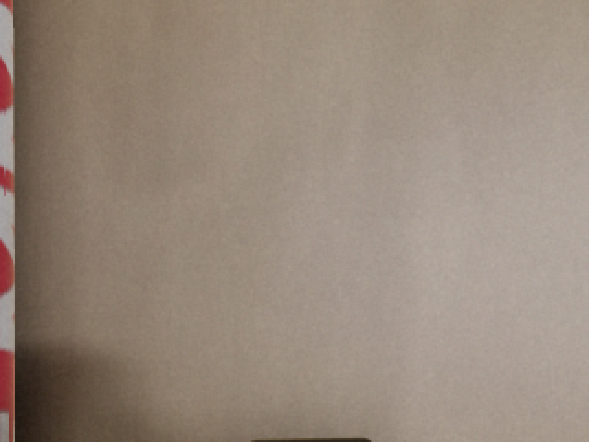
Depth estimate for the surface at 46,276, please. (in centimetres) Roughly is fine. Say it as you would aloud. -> Twelve centimetres
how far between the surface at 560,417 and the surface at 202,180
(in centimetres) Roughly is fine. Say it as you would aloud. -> Three centimetres
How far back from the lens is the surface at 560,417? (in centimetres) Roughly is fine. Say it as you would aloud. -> Thirteen centimetres
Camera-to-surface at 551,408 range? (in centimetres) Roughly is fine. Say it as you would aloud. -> Thirteen centimetres
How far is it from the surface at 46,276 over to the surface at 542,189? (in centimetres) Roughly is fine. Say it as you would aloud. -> Four centimetres
